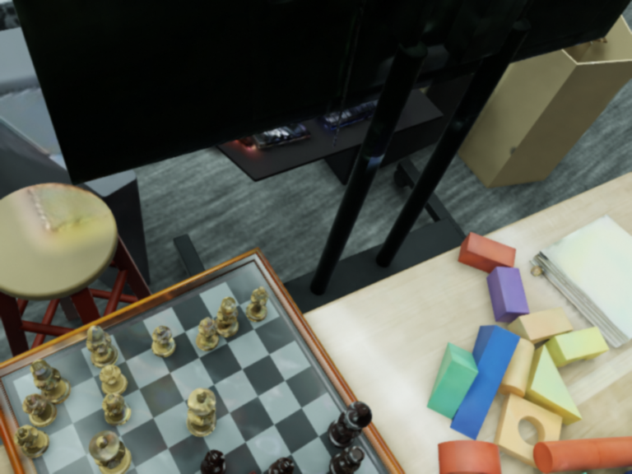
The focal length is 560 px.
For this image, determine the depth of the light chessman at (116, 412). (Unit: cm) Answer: 60.5 cm
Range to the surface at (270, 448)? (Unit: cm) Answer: 65.6 cm
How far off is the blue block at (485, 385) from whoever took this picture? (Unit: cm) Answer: 73.3 cm
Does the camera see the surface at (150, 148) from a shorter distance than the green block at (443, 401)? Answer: No
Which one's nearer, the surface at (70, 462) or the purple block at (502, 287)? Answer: The surface at (70, 462)
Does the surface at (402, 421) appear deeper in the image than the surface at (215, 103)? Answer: No
